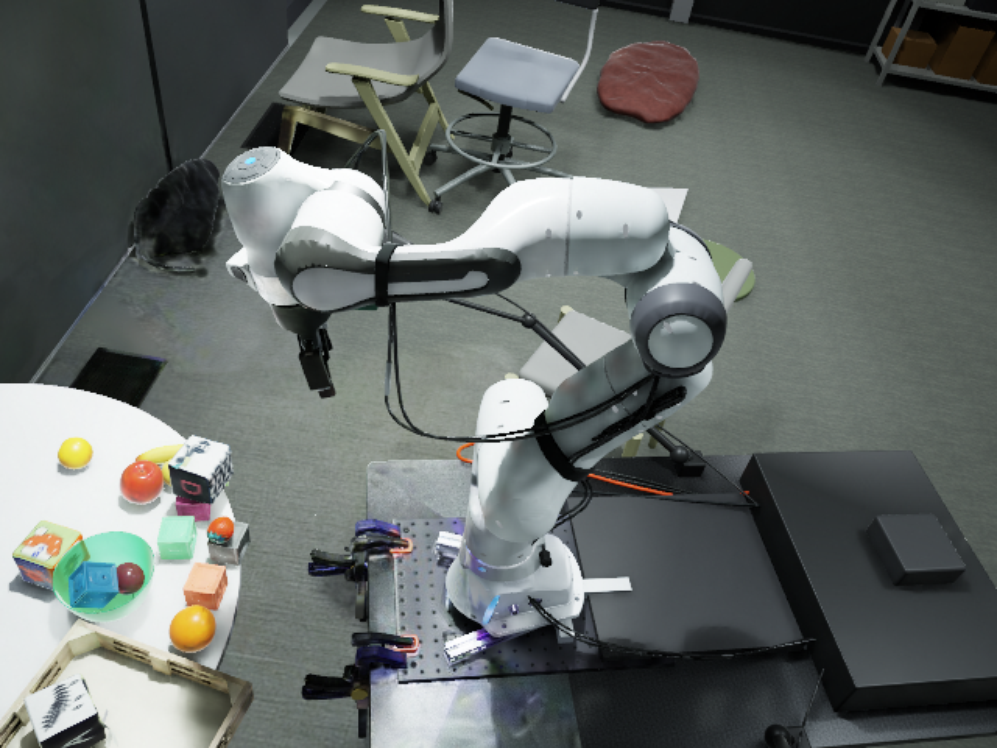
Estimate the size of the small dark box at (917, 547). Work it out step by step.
True size: about 12.9 cm
Edge pixels: (883, 566), (945, 534)
Size in pixels = sqrt((945 - 883)^2 + (566 - 534)^2) = 70 px
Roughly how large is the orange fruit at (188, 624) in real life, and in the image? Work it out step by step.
True size: about 7.0 cm
Edge pixels: (177, 613), (208, 644)
Size in pixels = sqrt((208 - 177)^2 + (644 - 613)^2) = 44 px
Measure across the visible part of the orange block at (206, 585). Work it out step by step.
True size: about 6.7 cm
Edge pixels: (185, 582), (225, 589)
Size in pixels = sqrt((225 - 185)^2 + (589 - 582)^2) = 41 px
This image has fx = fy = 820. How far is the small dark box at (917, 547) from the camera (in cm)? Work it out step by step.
Distance = focal length * true size / size in pixels = 820 * 12.9 / 70 = 151.1 cm
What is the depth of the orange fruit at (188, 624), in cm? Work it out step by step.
Distance = focal length * true size / size in pixels = 820 * 7.0 / 44 = 130.5 cm
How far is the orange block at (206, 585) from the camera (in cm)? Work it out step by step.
Distance = focal length * true size / size in pixels = 820 * 6.7 / 41 = 134.0 cm
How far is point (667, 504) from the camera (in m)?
1.58
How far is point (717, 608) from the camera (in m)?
1.43
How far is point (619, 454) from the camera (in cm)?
278.0
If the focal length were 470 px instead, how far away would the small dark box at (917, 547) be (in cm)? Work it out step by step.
Distance = focal length * true size / size in pixels = 470 * 12.9 / 70 = 86.6 cm
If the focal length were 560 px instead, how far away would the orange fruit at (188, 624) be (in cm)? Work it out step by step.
Distance = focal length * true size / size in pixels = 560 * 7.0 / 44 = 89.1 cm
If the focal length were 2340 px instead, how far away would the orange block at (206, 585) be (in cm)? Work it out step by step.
Distance = focal length * true size / size in pixels = 2340 * 6.7 / 41 = 382.4 cm
